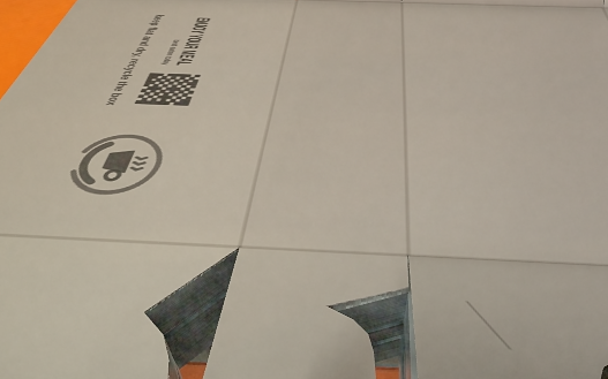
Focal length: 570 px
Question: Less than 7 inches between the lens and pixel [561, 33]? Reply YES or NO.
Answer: NO.

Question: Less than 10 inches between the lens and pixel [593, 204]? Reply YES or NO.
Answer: YES.

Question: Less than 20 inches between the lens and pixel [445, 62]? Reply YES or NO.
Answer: YES.

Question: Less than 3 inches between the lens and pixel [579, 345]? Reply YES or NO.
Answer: NO.

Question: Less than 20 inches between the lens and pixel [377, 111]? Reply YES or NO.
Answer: YES.

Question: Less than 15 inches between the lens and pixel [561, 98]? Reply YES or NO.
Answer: YES.

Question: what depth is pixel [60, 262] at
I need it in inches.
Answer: 7.5

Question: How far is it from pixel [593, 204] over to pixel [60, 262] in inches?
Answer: 7.2

